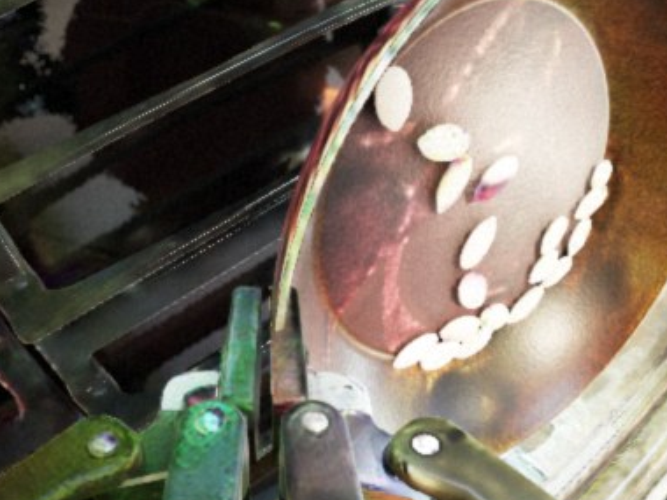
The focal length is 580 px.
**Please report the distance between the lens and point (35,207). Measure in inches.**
8.3 inches

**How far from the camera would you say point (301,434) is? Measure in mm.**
95 millimetres

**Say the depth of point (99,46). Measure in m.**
0.198 metres

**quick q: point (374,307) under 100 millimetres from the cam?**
nope

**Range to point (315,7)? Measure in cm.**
24.3 centimetres

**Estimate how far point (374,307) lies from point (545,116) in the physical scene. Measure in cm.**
9.0 centimetres

